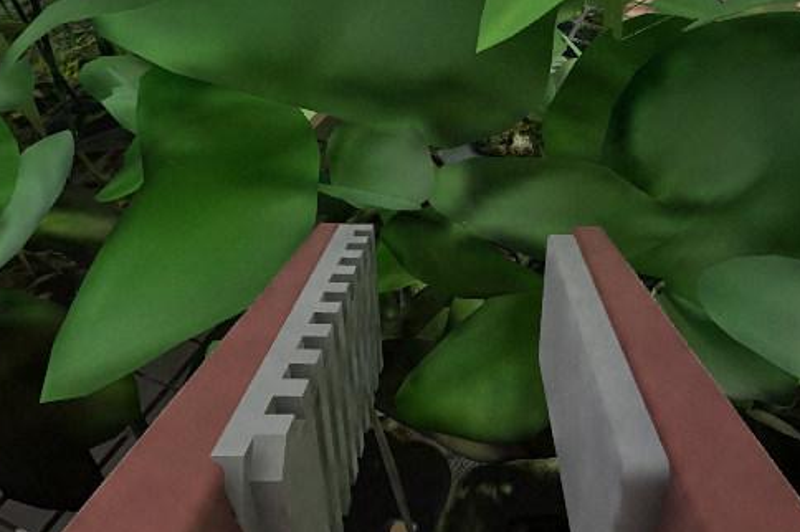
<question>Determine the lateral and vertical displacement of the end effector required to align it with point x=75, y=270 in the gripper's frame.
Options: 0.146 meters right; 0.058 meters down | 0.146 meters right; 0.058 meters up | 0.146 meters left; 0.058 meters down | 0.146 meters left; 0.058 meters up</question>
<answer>0.146 meters left; 0.058 meters down</answer>
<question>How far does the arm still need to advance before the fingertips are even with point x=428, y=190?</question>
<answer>0.016 meters</answer>
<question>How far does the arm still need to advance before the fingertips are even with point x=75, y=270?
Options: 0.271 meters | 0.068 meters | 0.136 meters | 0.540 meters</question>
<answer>0.136 meters</answer>
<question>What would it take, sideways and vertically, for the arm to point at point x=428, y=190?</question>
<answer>0.005 meters left; 0.009 meters up</answer>
